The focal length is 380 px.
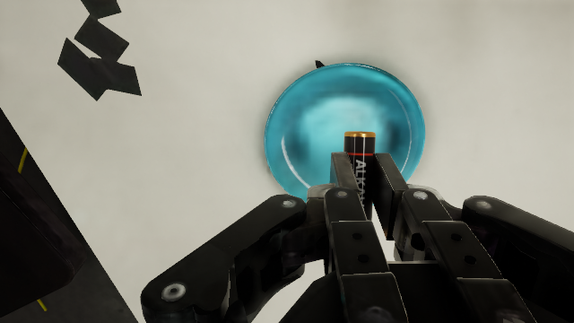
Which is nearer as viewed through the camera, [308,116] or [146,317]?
[146,317]

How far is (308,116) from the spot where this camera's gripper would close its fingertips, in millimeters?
77

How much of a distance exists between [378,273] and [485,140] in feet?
0.653

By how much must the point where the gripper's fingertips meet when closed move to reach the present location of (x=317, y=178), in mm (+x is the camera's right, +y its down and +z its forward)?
(-11, 6, 84)

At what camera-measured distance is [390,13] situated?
0.219 m

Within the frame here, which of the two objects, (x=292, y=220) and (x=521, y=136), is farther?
(x=521, y=136)

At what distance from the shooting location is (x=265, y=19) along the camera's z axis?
0.221 metres

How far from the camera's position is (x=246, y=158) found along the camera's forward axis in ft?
0.838

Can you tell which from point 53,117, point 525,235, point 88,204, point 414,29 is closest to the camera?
point 525,235

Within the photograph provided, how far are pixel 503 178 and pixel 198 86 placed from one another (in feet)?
0.688

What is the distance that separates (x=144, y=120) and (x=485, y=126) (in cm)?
21.7

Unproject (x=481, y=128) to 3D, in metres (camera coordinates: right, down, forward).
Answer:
(0.124, -0.021, 0.246)

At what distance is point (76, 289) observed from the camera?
1.280 meters

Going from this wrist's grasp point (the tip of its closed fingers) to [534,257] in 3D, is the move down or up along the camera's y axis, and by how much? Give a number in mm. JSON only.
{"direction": "down", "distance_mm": 21}

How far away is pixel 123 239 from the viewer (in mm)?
282

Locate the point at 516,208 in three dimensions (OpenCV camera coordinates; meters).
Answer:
(0.072, 0.015, 0.120)

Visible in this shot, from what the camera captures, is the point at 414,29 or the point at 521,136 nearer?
the point at 414,29

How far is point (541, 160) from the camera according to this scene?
0.834 feet

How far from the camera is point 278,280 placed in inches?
4.70

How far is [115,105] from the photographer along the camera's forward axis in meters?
0.242

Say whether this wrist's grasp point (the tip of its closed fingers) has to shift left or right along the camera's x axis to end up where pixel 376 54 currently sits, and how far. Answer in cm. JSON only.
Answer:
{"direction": "right", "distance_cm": 2.1}

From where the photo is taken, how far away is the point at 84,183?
0.866 ft

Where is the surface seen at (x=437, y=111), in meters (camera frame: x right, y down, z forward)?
(0.094, -0.031, 0.242)

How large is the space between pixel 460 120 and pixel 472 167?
0.035m

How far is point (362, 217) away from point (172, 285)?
0.187ft

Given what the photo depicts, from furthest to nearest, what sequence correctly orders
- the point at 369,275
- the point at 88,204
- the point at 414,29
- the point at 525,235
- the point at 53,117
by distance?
the point at 88,204, the point at 53,117, the point at 414,29, the point at 525,235, the point at 369,275

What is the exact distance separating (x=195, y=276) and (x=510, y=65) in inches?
8.83
